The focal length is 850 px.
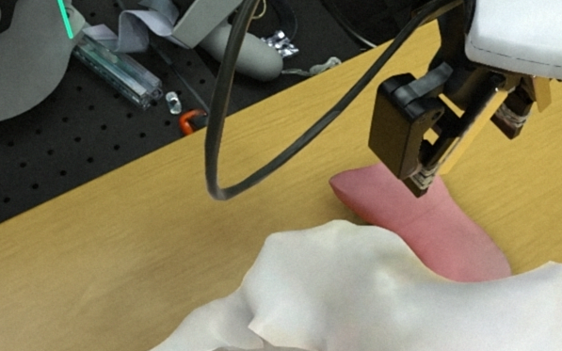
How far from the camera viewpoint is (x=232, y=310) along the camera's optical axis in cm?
44.5

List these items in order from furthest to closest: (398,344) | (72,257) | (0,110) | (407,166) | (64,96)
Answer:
(64,96), (0,110), (72,257), (407,166), (398,344)

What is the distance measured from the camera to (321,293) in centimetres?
40.7

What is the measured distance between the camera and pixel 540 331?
1.202 feet

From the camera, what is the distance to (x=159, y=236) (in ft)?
1.933

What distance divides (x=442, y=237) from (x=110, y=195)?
9.15 inches

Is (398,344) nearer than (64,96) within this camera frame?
Yes

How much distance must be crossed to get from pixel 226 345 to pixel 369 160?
0.233m

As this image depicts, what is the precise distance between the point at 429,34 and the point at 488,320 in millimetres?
382

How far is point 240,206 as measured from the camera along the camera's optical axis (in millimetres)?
604

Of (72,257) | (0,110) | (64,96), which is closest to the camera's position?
(72,257)

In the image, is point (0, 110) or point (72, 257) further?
point (0, 110)

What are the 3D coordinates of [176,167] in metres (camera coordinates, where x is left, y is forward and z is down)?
(0.075, 0.620, -0.006)

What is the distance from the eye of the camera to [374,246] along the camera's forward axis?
15.68 inches

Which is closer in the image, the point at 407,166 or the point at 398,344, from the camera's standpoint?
the point at 398,344

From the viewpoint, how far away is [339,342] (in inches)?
15.28

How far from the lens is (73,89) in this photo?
81.0 centimetres

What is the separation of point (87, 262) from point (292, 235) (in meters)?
0.210

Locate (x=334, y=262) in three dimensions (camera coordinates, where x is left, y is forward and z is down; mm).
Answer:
(-26, 404, 41)

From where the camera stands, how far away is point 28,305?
1.836 feet

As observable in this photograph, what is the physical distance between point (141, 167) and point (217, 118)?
378 mm

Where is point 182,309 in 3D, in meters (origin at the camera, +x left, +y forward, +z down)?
(0.063, 0.562, 0.086)

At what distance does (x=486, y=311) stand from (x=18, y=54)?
49.5 centimetres
